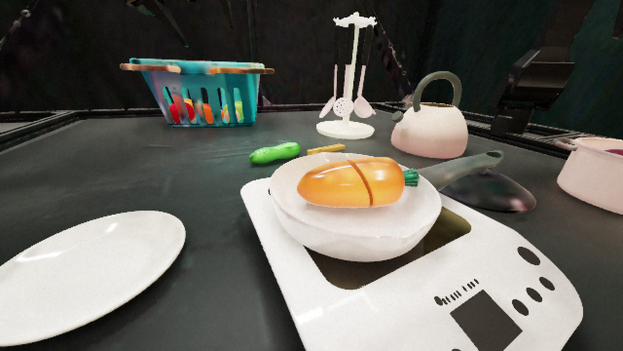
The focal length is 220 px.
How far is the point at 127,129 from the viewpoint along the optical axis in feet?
1.46

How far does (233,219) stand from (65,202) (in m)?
0.17

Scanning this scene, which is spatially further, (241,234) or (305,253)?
(241,234)

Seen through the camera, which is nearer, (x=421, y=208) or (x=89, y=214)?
(x=421, y=208)

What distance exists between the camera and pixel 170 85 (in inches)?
16.20

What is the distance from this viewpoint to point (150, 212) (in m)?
0.18

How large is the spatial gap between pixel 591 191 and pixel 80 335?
1.438 feet

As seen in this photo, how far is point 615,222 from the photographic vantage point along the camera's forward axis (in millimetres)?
207

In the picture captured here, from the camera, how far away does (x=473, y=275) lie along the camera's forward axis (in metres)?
0.11

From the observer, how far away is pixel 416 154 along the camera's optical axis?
14.02 inches

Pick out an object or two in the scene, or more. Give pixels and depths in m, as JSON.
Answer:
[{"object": "toy kettle", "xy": [413, 131], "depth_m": 0.351}, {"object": "toy utensil stand", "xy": [348, 131], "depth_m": 0.455}, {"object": "turquoise basket", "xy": [191, 74], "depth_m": 0.392}, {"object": "white round plate", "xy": [40, 306], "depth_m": 0.117}, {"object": "orange toy vegetable", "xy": [383, 175], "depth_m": 0.134}]

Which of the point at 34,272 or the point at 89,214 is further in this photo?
the point at 89,214

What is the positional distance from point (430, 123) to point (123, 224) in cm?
39.4

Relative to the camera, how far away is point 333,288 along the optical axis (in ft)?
0.33

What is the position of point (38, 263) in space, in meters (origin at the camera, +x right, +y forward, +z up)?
(-0.175, 0.138, -0.057)

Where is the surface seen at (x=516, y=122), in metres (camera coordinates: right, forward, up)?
(0.411, 0.432, 0.106)

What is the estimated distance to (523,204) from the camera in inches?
8.68

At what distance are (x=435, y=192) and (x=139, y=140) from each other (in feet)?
1.51
